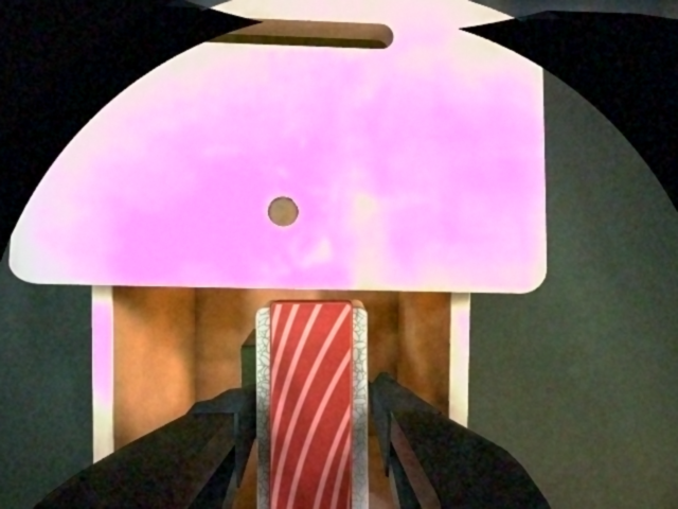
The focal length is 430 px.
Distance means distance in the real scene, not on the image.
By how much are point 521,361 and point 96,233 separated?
0.691 ft

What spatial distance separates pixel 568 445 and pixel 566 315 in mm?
69

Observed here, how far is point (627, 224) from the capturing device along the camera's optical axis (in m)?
0.242

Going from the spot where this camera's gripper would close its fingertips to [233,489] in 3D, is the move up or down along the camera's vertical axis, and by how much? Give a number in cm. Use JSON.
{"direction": "down", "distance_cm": 2.0}

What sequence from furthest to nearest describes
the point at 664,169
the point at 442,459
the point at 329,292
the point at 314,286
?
the point at 329,292, the point at 314,286, the point at 442,459, the point at 664,169

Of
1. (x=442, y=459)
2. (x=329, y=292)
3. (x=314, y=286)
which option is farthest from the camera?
(x=329, y=292)

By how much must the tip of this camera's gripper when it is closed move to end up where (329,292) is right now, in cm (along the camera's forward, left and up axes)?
(6.2, -0.4, 2.9)

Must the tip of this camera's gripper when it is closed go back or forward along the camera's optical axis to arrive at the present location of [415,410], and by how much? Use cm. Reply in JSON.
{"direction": "back", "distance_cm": 3.2}

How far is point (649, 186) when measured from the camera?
0.244 metres

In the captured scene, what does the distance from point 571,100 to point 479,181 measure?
0.542 feet

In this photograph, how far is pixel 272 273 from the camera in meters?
0.120

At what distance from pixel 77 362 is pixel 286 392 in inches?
5.96

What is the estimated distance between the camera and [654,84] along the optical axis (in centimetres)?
1.4

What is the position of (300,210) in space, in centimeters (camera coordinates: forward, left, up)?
(12.2, 1.1, 1.2)

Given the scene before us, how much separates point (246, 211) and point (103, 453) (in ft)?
0.276

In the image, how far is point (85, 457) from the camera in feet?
0.712

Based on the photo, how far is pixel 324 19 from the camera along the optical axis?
0.127 m

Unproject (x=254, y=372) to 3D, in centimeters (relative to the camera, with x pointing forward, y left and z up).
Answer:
(17.7, 3.5, -4.9)

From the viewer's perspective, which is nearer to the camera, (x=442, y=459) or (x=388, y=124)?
(x=442, y=459)

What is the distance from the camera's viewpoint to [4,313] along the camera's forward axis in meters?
0.220

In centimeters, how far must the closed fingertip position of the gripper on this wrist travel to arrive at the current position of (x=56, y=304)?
15.4

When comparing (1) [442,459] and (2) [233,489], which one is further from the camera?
(2) [233,489]

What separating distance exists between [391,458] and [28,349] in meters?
0.197

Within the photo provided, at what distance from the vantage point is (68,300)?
0.729 ft

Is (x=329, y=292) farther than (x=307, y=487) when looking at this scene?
Yes

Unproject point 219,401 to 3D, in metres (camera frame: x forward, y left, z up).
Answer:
(0.132, 0.036, -0.045)

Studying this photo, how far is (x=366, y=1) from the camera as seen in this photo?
0.419 feet
